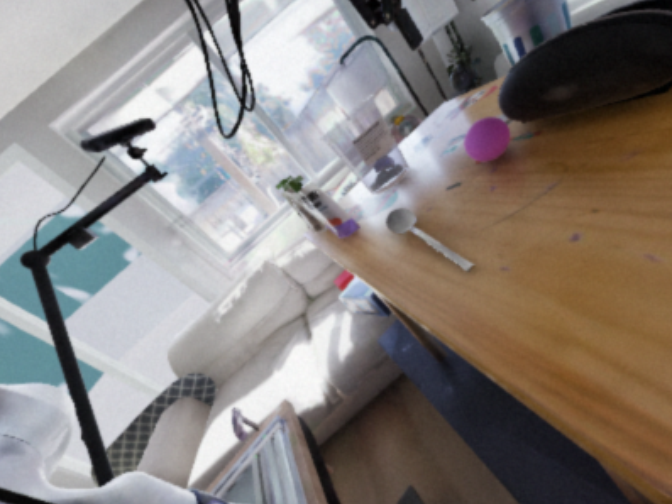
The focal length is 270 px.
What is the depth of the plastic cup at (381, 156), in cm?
45.1
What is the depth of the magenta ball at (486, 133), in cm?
29.5
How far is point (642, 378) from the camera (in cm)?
11.4
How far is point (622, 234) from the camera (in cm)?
16.4
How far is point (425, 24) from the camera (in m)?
1.63
